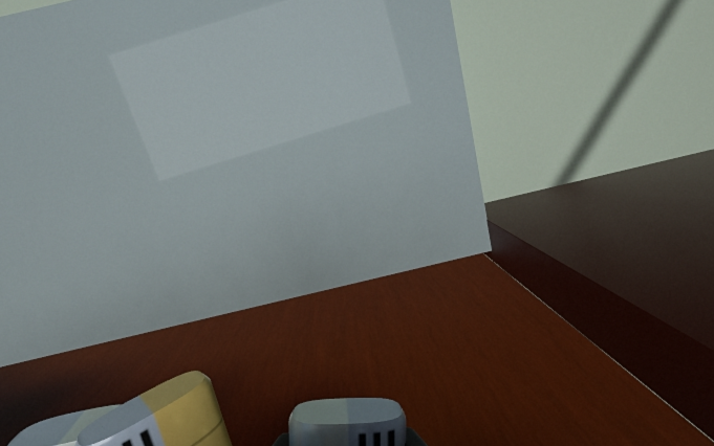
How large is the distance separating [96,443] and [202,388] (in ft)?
0.062

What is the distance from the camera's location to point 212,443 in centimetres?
8.5

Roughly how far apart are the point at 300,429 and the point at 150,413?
2.9cm

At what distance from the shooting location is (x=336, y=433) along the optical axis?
0.084 metres

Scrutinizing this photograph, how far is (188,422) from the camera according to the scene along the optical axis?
3.20 inches

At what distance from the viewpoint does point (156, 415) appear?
78mm

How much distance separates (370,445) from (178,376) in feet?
0.142

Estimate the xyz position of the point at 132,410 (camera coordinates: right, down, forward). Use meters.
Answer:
(-0.043, 0.038, 0.080)

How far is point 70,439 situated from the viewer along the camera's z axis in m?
0.082

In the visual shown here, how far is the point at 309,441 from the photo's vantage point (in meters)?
0.084

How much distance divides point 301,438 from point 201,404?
0.021 meters

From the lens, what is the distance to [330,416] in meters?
0.087

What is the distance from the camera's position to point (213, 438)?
85mm

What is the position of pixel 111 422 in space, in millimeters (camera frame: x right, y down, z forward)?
(-46, 39, 78)

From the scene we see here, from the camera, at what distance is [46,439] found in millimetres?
83

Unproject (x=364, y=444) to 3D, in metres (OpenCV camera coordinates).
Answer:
(0.001, 0.046, 0.084)
